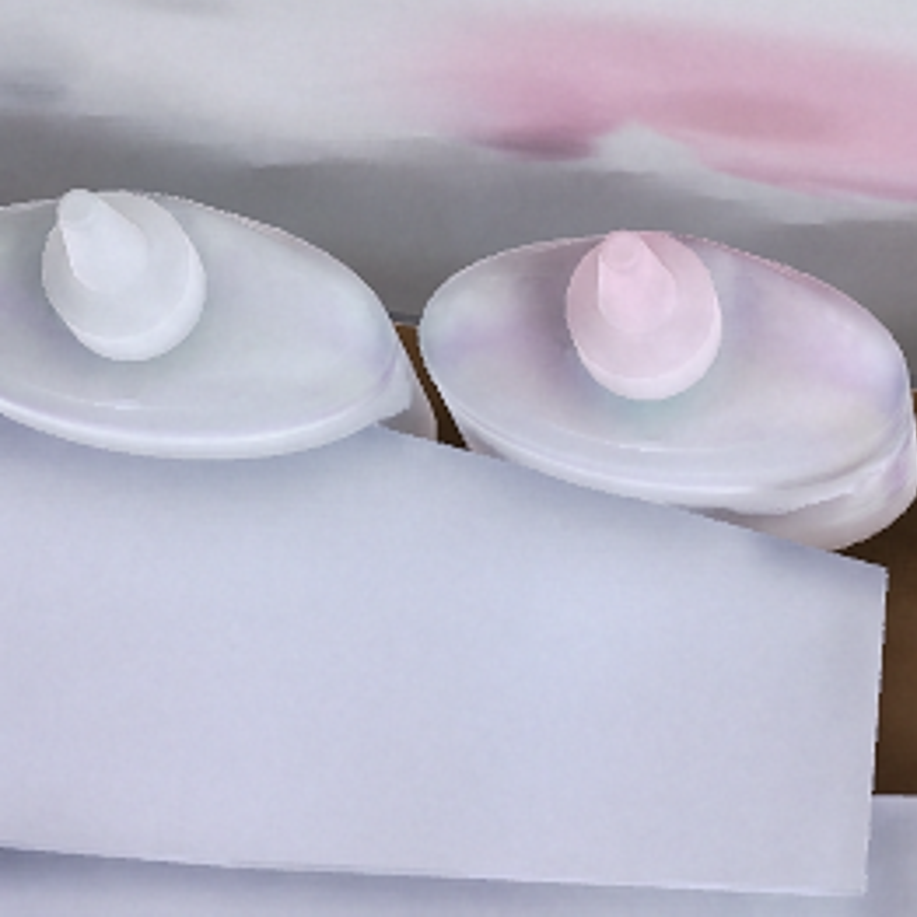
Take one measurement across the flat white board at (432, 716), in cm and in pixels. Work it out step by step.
Actual size ≈ 4.6 cm
Endpoints: (425, 874), (446, 444)
Size in the image = √((446 − 425)² + (874 − 444)²) = 431 px
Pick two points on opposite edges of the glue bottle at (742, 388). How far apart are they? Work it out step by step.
Actual size ≈ 5.3 cm
Endpoints: (427, 304), (916, 435)
Size in the image = √((916 − 427)² + (435 − 304)²) = 506 px
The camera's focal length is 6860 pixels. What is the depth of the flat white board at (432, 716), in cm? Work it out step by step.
Distance = focal length × actual size ÷ size in the image = 6860 × 4.6 ÷ 431 = 73.2 cm
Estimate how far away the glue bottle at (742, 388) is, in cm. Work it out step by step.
Distance = focal length × actual size ÷ size in the image = 6860 × 5.3 ÷ 506 = 71.9 cm
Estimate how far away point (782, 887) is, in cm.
70.8
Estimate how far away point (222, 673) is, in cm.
71.2
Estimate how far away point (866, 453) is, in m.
0.707
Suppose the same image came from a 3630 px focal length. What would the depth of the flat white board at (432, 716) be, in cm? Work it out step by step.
Distance = focal length × actual size ÷ size in the image = 3630 × 4.6 ÷ 431 = 38.7 cm
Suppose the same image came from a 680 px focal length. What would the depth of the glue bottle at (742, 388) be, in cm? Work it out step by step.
Distance = focal length × actual size ÷ size in the image = 680 × 5.3 ÷ 506 = 7.1 cm
